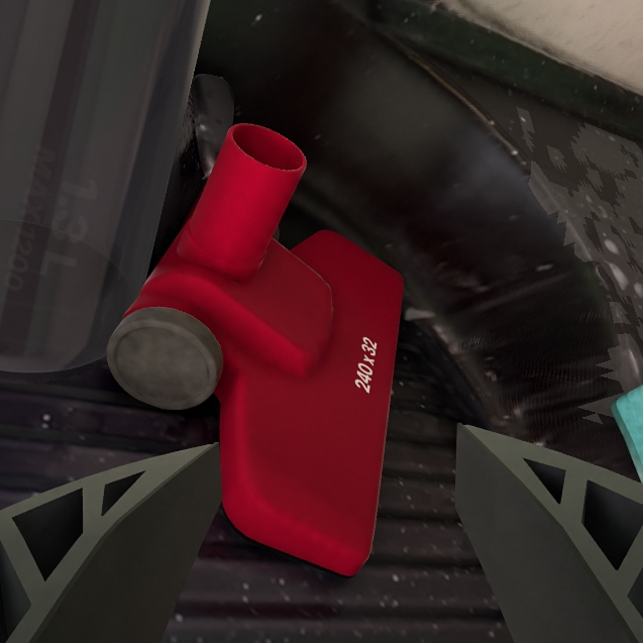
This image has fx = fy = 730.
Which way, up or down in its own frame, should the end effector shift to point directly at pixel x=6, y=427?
Down.
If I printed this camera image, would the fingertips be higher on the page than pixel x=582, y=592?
Yes.
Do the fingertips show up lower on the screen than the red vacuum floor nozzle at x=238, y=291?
Yes.
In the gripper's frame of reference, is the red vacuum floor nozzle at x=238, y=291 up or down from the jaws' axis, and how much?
Down 2.8 cm.
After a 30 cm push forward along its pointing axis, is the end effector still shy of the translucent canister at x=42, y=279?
No.
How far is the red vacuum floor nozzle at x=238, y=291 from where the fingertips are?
Around 24.3 cm.
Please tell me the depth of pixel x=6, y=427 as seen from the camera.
Around 30.4 cm.
